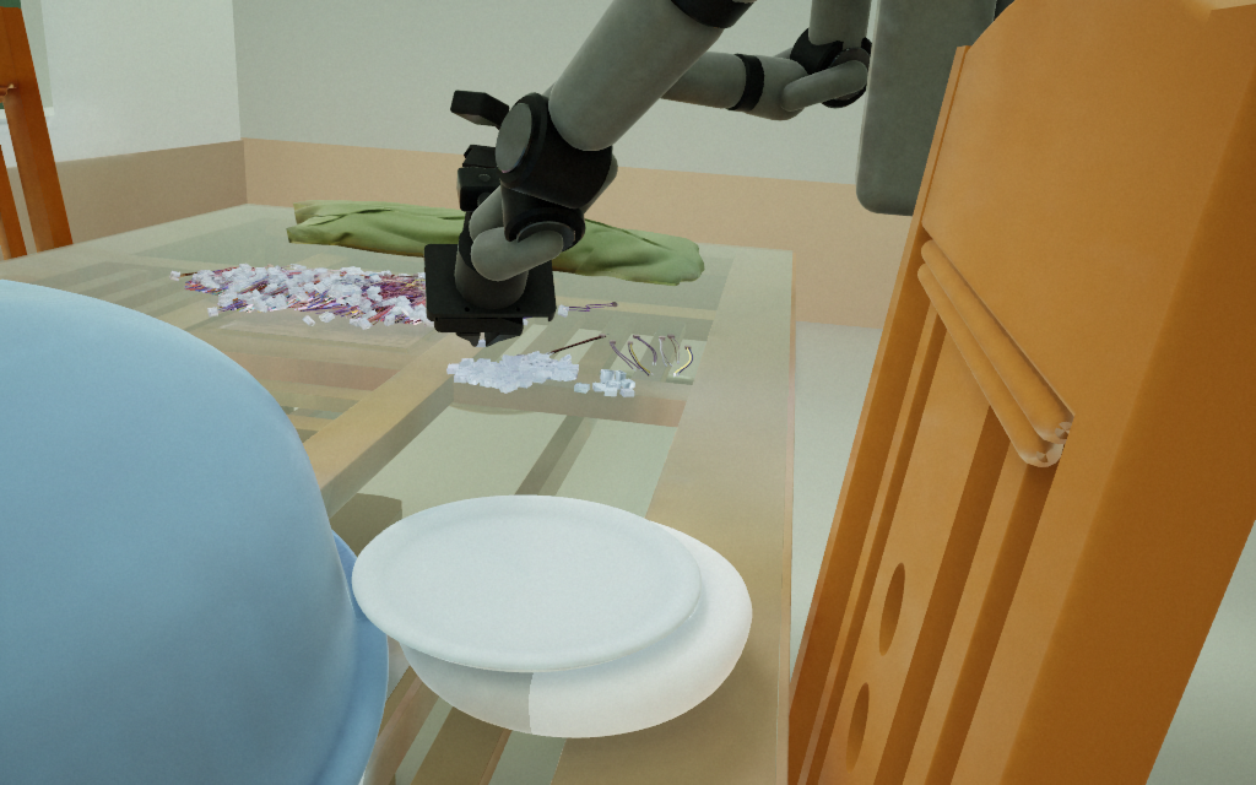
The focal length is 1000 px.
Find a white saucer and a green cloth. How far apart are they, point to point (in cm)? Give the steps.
White saucer: at (476, 601), depth ≈ 41.3 cm
Green cloth: at (373, 226), depth ≈ 130.9 cm
Offset across the image ≈ 40.6 cm
Depth offset = 130.9 − 41.3 = 89.6 cm
Straight-line distance = √(offset across the image² + depth offset²) = √(40.6² + 89.6²) = 98.4 cm
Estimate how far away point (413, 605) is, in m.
0.408
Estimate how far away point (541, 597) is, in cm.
41.9
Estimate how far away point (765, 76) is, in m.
1.141
